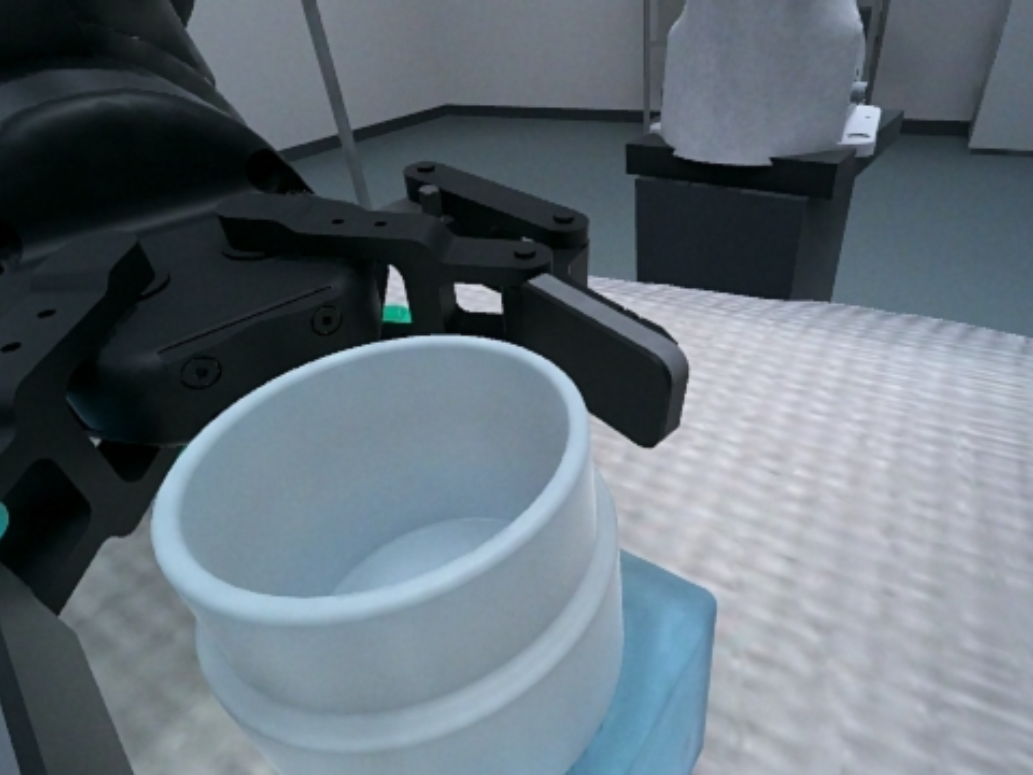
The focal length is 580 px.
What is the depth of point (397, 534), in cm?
9.7
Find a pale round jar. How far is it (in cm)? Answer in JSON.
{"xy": [468, 500], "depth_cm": 9.8}
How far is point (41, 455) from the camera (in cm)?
8.4
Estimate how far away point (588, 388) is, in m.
0.117
